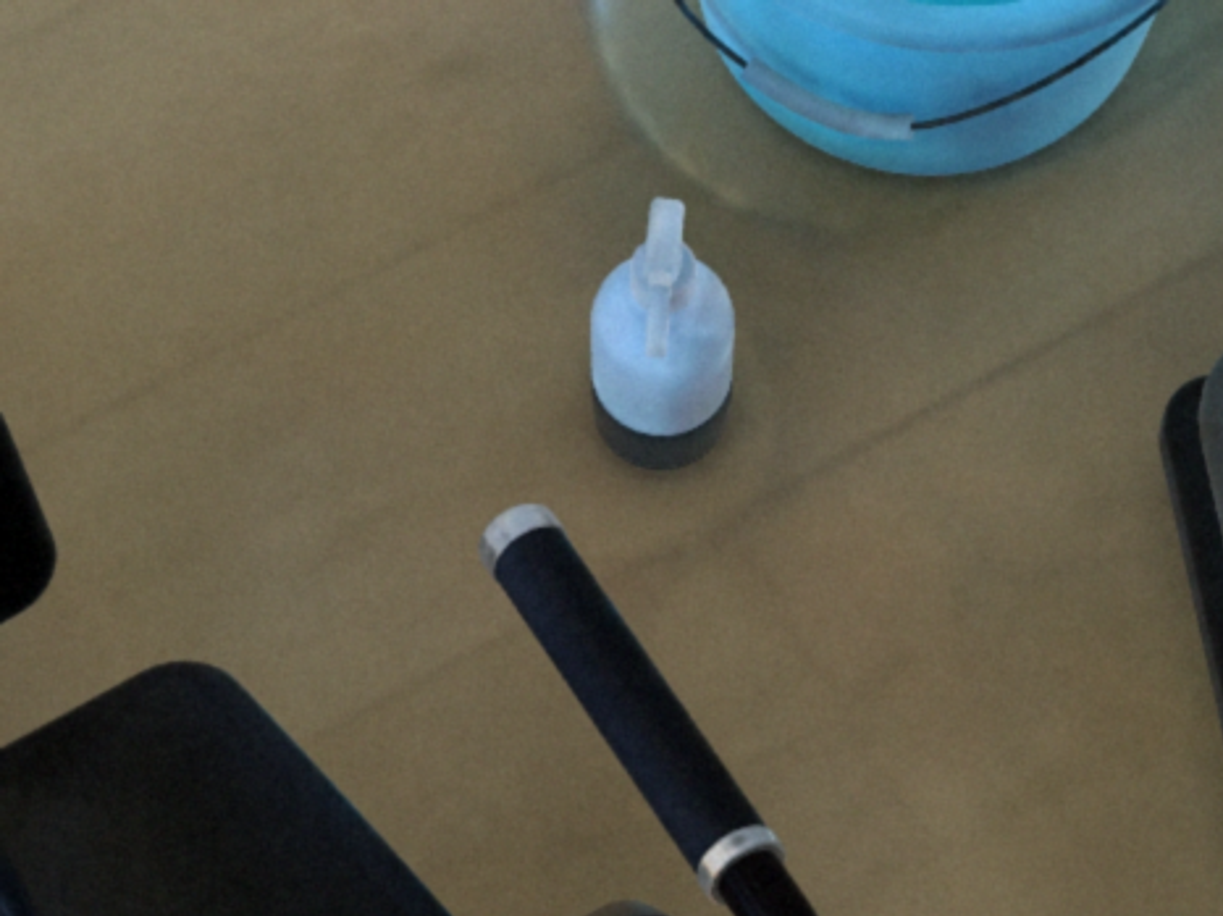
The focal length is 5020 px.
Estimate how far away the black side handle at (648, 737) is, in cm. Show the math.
Real size ≈ 3.0 cm
Endpoints: (619, 758), (687, 712)
Apparent size = √((687 - 619)² + (758 - 712)²) = 82 px
Distance from the camera = focal length × real size / apparent size = 5020 × 3.0 / 82 = 183.7 cm
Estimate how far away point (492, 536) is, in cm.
192.6
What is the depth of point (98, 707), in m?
1.929
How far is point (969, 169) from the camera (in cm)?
256.0
